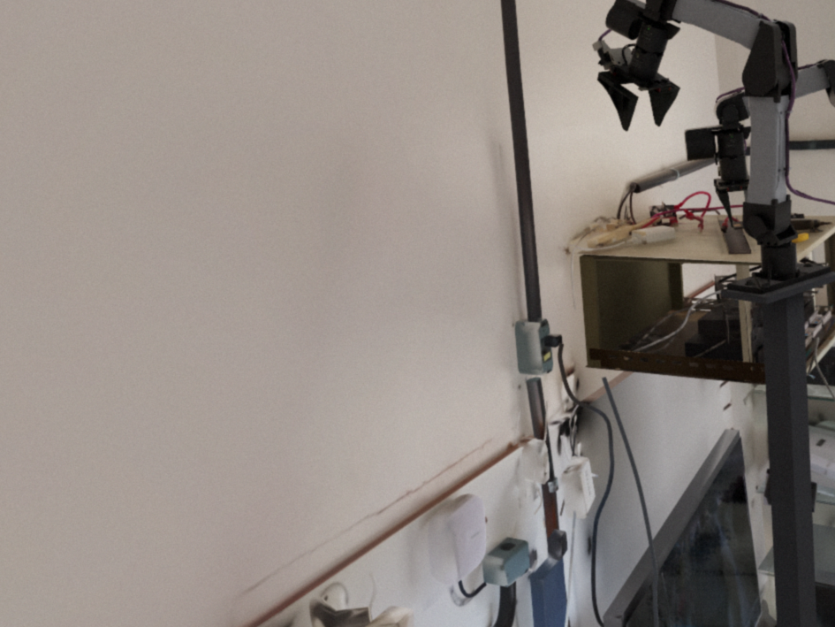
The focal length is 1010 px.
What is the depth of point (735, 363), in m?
2.137
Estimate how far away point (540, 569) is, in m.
2.077
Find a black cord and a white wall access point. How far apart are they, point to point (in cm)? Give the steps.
Black cord: pixel (596, 613), depth ≈ 220.5 cm
White wall access point: pixel (467, 522), depth ≈ 182.2 cm
Offset across the image ≈ 43.8 cm
Depth offset = 220.5 − 182.2 = 38.3 cm
Straight-line distance = √(offset across the image² + depth offset²) = √(43.8² + 38.3²) = 58.2 cm
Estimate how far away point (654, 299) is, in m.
2.670
